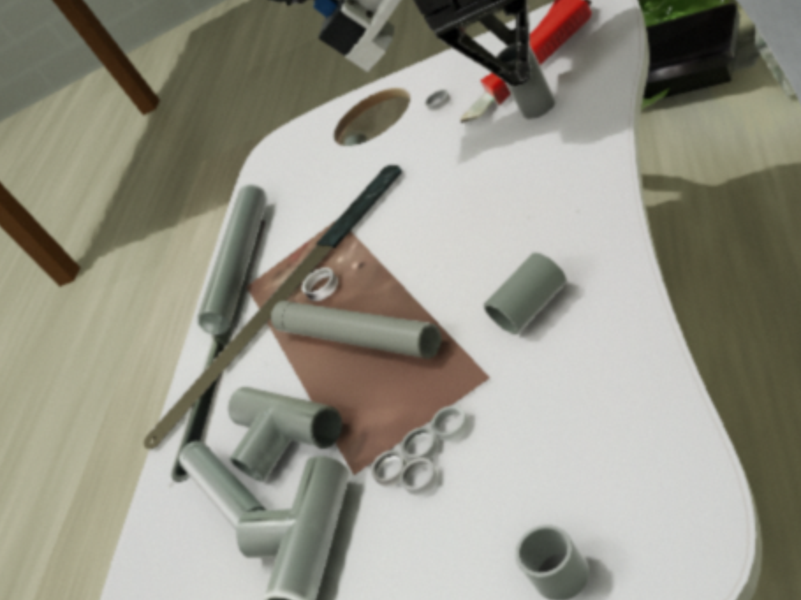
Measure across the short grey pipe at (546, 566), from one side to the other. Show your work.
Actual size ≈ 2.5 cm
Opposite edges: (528, 579), (575, 547)
Size in pixels = √((575 − 528)² + (579 − 547)²) = 57 px
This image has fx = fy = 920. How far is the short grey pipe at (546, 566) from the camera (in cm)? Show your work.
Distance from the camera = focal length × actual size ÷ size in pixels = 920 × 2.5 ÷ 57 = 40.4 cm
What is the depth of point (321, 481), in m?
0.509
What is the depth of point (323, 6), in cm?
65.2
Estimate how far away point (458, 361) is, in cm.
54.7
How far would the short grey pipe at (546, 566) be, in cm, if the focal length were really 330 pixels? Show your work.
Distance from the camera = focal length × actual size ÷ size in pixels = 330 × 2.5 ÷ 57 = 14.5 cm
